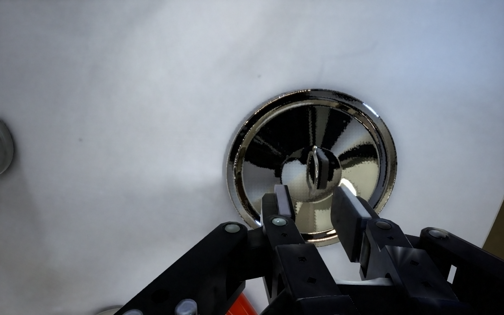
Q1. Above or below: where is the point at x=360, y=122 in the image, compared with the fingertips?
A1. Above

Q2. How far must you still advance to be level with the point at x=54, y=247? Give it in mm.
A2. About 23 mm

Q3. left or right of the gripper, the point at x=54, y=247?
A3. Left

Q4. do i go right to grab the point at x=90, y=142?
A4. No

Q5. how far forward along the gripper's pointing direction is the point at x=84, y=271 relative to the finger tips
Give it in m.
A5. About 0.023 m

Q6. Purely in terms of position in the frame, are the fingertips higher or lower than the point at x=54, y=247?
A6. Higher

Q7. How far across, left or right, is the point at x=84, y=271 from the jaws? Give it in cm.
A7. Left 14.3 cm

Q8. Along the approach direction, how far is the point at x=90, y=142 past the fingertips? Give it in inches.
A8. About 0.9 in

